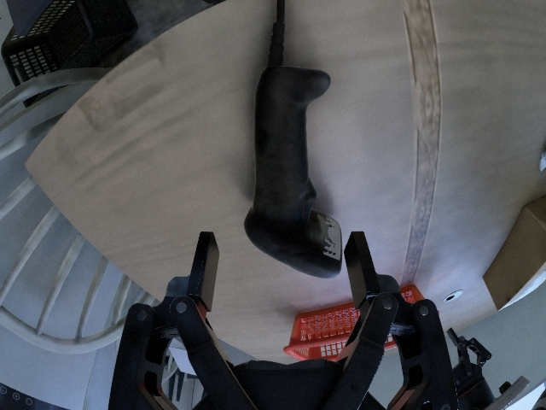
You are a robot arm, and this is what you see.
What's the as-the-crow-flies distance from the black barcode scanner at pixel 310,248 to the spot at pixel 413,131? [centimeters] About 13.6 cm, straight-line.
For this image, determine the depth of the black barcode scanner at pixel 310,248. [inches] Roughly 7.1 in.
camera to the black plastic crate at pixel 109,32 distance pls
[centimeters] It's 48.8 cm away.
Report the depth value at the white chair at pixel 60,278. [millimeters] It's roughly 232 mm from the lens.
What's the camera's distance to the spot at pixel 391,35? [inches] The camera is 4.9 in from the spot at pixel 391,35.
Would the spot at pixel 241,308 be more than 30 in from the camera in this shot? no
